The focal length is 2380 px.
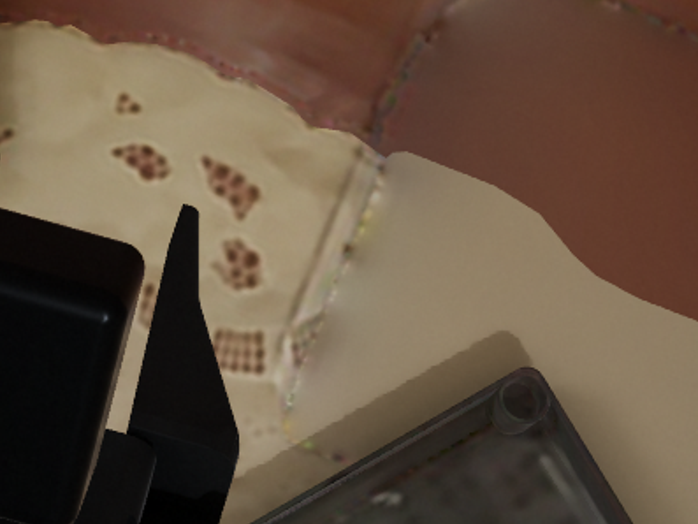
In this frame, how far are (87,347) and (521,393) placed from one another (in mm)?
451

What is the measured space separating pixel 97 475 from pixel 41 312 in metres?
0.08

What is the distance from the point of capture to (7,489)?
353 mm

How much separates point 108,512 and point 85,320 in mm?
75

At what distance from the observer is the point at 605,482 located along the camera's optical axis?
760mm

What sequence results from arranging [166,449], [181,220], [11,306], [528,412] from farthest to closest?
[528,412]
[181,220]
[166,449]
[11,306]

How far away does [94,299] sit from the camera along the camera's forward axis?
34.0cm

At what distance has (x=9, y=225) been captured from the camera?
0.35 metres

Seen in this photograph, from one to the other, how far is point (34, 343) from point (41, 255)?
0.01 m

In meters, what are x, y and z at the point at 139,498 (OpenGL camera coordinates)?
(-0.036, -0.041, -0.413)

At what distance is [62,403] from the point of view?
0.35 m

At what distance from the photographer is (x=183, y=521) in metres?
0.43

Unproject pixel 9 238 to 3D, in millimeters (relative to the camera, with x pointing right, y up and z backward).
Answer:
(-50, 3, -348)

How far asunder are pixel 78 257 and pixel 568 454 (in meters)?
0.45

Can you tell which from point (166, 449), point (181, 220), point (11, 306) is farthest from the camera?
point (181, 220)

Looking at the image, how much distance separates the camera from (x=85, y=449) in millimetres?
351

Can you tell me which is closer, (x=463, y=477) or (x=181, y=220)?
(x=181, y=220)

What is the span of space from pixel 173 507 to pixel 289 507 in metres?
0.32

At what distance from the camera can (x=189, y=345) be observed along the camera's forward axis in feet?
1.45

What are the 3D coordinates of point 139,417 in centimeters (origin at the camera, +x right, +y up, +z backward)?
(-3.7, -2.7, -41.9)

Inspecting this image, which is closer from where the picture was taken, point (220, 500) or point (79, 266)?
point (79, 266)

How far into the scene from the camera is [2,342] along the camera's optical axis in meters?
0.34

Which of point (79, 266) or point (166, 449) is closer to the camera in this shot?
point (79, 266)
